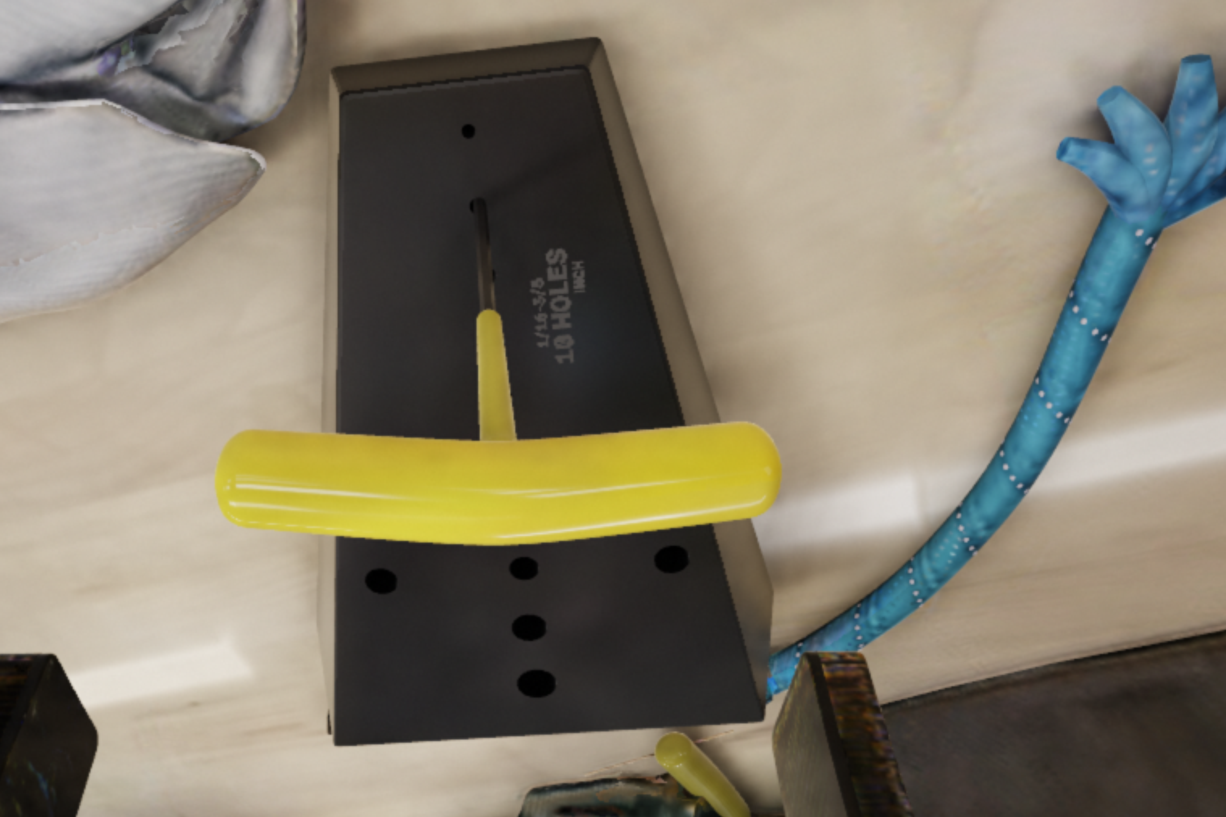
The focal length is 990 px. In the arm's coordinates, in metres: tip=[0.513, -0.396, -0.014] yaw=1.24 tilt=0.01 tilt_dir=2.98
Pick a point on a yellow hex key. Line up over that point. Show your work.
Yellow hex key: at (415, 501)
Where the gripper would land: (438, 542)
Offset right in the picture ≈ -0.003 m
Offset up in the picture ≈ 0.009 m
Picture right, in the arm's axes = (cos(yaw), sin(yaw)) = (cos(1.24), sin(1.24)) = (0.325, 0.946)
Picture up, in the arm's axes = (-sin(yaw), cos(yaw)) = (-0.946, 0.325)
Move = offset right · picture right + offset up · picture up = -0.003 · (0.325, 0.946) + 0.009 · (-0.946, 0.325) = (-0.009, 0.000) m
New position = tip + move = (0.513, -0.396) + (-0.009, 0.000) = (0.504, -0.396) m
Length of the move = √((-0.009)² + 0.000²) = 0.009 m
Lined up to begin with (within 0.02 m)? 0.009 < 0.02, so yes
